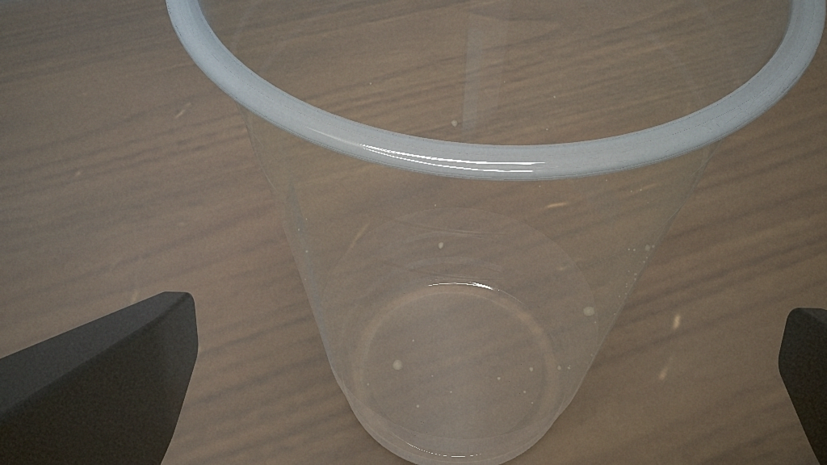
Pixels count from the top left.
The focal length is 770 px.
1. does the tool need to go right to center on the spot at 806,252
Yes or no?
yes
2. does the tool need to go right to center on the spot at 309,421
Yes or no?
no
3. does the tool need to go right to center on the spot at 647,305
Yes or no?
yes
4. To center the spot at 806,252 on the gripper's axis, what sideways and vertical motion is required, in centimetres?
right by 10.7cm, down by 3.5cm
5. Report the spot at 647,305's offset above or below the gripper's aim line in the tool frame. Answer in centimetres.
down by 4.4cm
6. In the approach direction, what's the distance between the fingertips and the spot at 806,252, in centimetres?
11.7cm
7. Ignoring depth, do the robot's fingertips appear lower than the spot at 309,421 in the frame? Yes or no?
no
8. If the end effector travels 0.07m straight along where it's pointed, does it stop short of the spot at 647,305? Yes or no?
yes
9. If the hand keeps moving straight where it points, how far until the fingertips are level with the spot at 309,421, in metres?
0.065m
